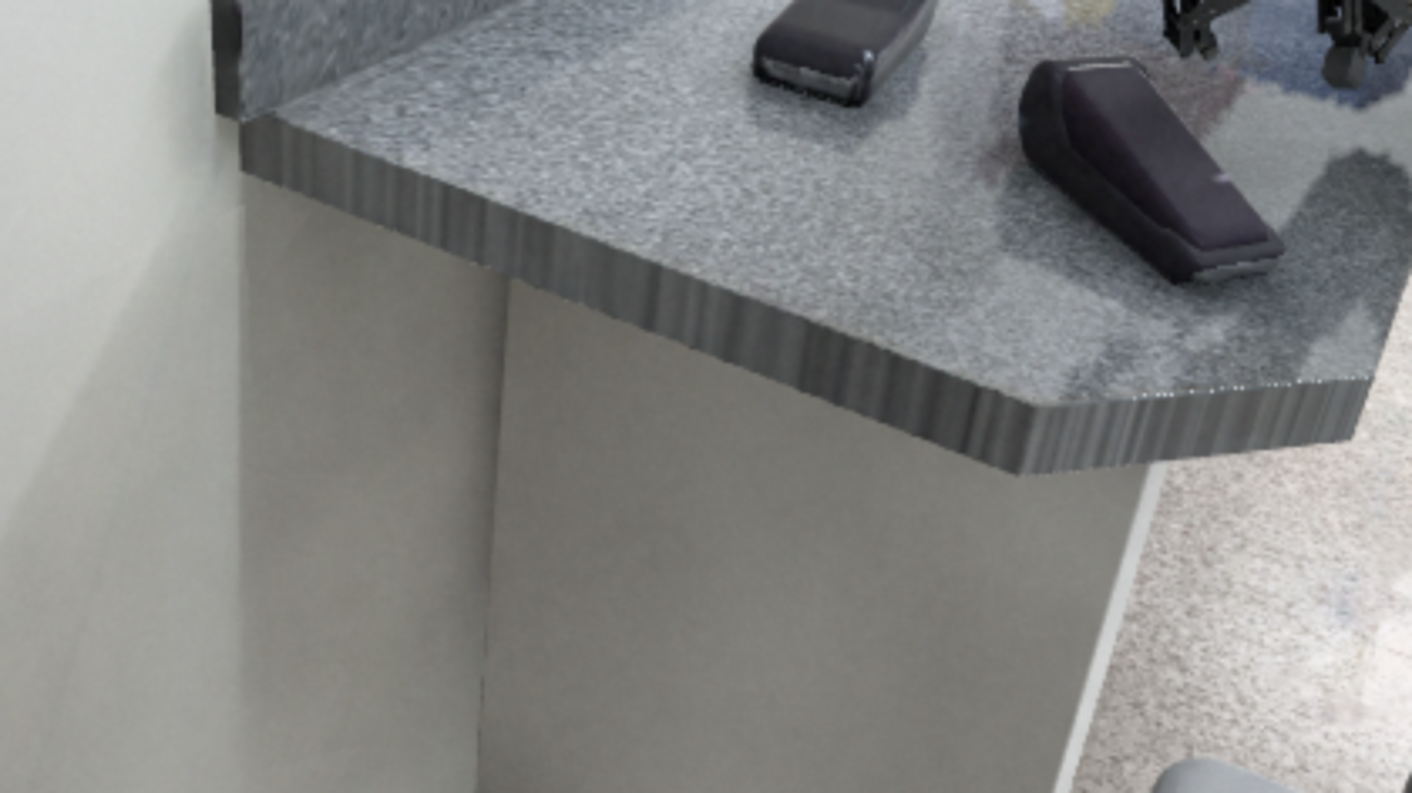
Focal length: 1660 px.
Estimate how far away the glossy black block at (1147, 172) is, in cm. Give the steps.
True size ≈ 7.6 cm
Edges: (1090, 218), (1196, 134)
Size in pixels = sqrt((1196 - 1090)^2 + (218 - 134)^2) = 135 px
Depth = focal length * true size / size in pixels = 1660 * 7.6 / 135 = 93.5 cm
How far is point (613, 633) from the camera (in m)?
1.244
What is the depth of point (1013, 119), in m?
1.005
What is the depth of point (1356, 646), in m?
2.089
